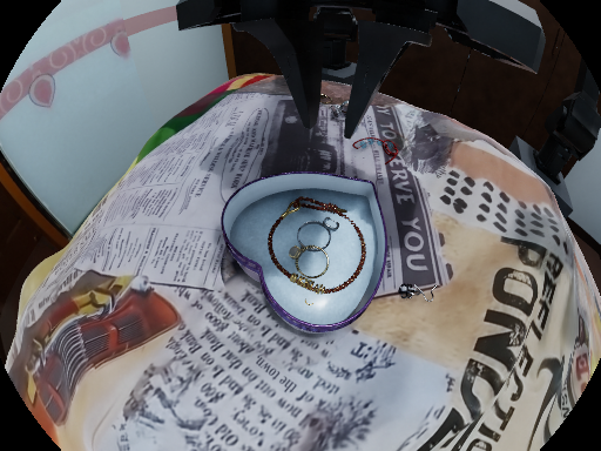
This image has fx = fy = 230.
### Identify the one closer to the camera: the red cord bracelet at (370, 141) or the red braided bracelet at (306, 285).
The red braided bracelet

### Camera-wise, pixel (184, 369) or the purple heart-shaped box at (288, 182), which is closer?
Pixel (184, 369)

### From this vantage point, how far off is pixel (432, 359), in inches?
Roughly 3.8 inches

